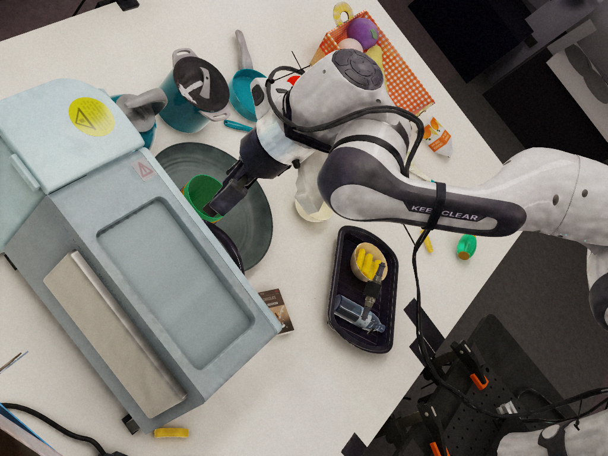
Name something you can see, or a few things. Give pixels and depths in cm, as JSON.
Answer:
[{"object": "cookware", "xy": [195, 91], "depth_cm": 134.7}, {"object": "teal pot", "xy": [179, 114], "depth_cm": 136.4}, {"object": "light blue toaster oven", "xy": [158, 293], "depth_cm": 100.7}, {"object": "teal kettle", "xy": [154, 94], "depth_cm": 123.6}, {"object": "toy juice carton", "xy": [444, 144], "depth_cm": 183.6}]

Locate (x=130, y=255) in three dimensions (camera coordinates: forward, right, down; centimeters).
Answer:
(100.7, -22.4, 3.5)

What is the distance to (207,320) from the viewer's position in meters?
1.034

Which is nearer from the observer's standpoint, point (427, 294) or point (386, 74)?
point (427, 294)

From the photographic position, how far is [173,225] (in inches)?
42.01

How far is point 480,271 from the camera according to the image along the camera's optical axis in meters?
1.769

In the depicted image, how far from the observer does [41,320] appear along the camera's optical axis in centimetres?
109.8

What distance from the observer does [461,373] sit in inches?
60.82

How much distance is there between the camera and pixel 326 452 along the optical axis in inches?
51.06

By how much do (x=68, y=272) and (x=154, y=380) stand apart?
0.174 meters

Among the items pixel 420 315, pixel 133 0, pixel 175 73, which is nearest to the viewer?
pixel 420 315

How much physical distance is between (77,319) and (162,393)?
153 mm

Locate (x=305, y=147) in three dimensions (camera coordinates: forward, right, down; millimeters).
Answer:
(1041, 2, -107)

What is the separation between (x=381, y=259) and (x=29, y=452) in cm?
82.3

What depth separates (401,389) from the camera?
57.54 inches

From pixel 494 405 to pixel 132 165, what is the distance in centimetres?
89.6

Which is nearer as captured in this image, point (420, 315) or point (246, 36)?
point (420, 315)

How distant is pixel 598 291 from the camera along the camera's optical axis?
39.63 inches
